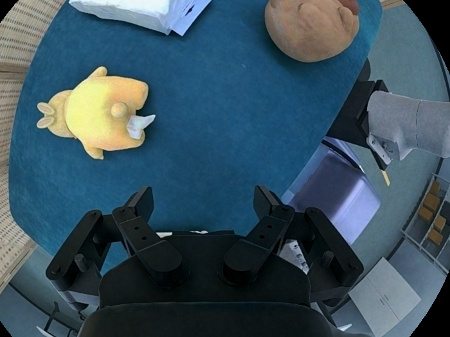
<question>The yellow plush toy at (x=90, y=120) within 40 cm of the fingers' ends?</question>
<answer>Yes</answer>
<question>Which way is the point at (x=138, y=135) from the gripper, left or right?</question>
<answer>Left</answer>
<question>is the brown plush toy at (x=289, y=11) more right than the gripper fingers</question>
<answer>Yes</answer>
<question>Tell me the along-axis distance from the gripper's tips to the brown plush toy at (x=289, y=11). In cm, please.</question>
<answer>~8.1 cm</answer>
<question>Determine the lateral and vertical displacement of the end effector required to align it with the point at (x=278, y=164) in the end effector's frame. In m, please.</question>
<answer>Right 0.150 m, then down 0.027 m</answer>
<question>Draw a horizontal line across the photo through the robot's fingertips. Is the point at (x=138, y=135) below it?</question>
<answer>No</answer>
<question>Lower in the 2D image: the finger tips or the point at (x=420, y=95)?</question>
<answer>The finger tips</answer>
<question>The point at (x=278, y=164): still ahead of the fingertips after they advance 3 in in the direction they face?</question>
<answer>Yes</answer>
